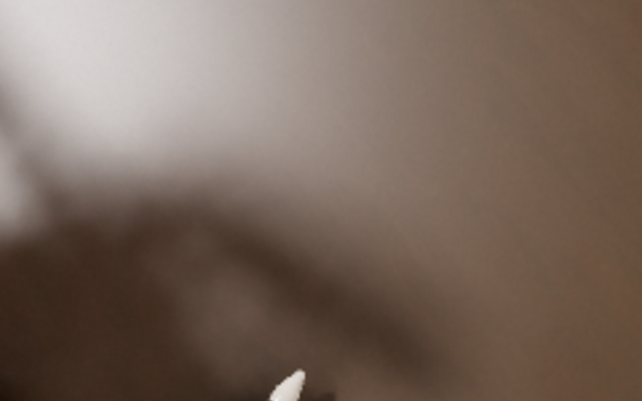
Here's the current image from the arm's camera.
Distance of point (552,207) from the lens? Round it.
about 27cm

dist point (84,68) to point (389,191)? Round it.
about 7cm

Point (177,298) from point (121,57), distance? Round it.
about 6cm

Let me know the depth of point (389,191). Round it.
about 27cm

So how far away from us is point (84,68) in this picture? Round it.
about 29cm

